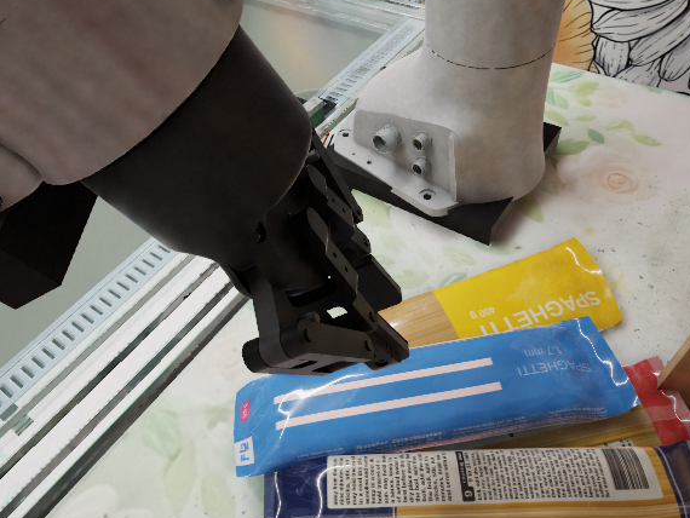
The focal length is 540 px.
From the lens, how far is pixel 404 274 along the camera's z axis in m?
0.505

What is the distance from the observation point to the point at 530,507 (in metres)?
0.330

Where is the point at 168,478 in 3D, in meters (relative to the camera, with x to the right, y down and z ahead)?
(-0.132, 0.165, 0.405)

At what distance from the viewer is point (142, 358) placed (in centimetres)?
47.4

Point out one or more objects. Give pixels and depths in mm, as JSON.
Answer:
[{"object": "blue pasta packet", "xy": [270, 433], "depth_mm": 370}]

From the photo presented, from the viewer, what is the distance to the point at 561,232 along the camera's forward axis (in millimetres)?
519

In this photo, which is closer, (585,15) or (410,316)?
(410,316)

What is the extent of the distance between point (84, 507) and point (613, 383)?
394mm

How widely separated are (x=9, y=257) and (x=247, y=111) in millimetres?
90

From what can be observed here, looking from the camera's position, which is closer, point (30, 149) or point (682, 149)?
point (30, 149)

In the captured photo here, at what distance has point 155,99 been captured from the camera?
14.0 cm

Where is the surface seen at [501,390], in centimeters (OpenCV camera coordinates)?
(10.8, 9.1, 37.1)

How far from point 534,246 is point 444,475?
25.4 centimetres

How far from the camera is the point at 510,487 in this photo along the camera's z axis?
1.104ft

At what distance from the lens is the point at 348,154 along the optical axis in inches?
22.64

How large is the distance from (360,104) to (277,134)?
38.7cm

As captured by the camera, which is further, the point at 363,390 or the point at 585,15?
the point at 585,15

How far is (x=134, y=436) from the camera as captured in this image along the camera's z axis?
429 millimetres
